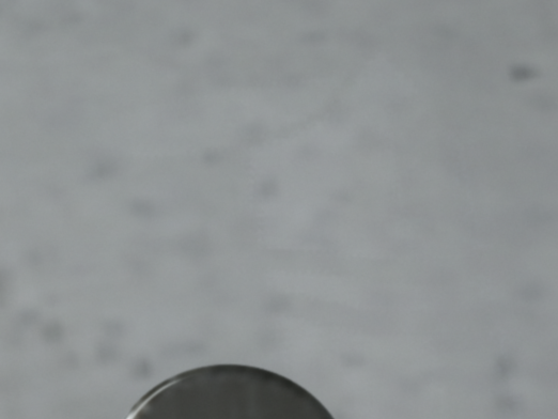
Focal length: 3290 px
what depth is the point at (x=479, y=264) at
Use meters.
0.512 m
How far is the point at (x=37, y=358) located from the point at (x=479, y=264) (meters)?
0.070 m
Depth to the point at (x=37, y=358), please. Use meters.
0.500 m
What's the depth to the point at (x=223, y=52) (meters)?
0.525 m
Distance of the point at (x=455, y=67) relative to the point at (x=119, y=348) (meters)?
0.073 m
How far into the scene is the point at (x=321, y=186), counting from the camera (meters)?
0.516 m
How far from the point at (x=53, y=279) is the point at (x=321, y=186) (meters)?
0.045 m
